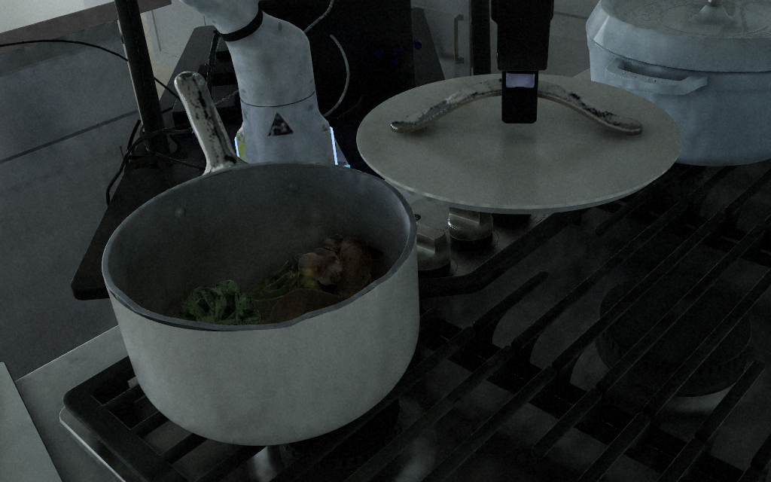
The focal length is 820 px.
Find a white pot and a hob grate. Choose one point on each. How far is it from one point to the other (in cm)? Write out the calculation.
White pot: pixel (314, 382), depth ≈ 47.1 cm
Hob grate: pixel (600, 429), depth ≈ 54.8 cm
Offset in the image plane ≈ 19.1 cm
Depth offset = 54.8 - 47.1 = 7.7 cm
Straight-line distance = √(offset in the image plane² + depth offset²) = √(19.1² + 7.7²) = 20.6 cm
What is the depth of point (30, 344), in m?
1.794
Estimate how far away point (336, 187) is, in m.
0.605
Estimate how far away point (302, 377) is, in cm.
46.6
